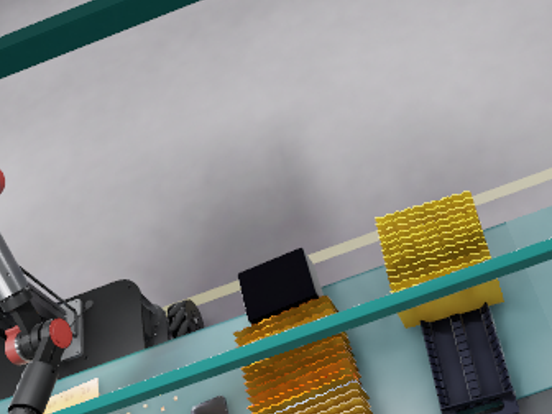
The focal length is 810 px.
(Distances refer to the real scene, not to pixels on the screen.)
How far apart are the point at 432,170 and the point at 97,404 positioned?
1.745 metres

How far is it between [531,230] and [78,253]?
6.353ft

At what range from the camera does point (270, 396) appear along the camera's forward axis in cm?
155.3

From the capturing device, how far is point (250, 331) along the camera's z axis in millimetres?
1632

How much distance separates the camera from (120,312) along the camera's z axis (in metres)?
2.475

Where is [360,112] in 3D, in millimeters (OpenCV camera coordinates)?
(318, -354, 2987)

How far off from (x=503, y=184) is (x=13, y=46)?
214.7cm

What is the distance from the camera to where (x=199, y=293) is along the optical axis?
280.7cm

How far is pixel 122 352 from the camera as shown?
239.6 cm

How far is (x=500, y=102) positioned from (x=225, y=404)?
5.319ft

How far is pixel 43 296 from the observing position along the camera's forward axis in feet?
7.978

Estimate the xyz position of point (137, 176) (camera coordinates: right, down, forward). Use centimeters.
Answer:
(-53.9, -12.1, 321.2)

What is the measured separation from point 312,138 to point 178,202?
55.9cm

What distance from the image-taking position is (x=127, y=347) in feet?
7.873

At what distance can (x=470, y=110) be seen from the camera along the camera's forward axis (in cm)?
281.1

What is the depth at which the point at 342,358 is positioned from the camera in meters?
1.541

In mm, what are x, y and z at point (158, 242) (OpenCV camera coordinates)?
(-424, 127, 2993)

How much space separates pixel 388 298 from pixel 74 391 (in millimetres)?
936
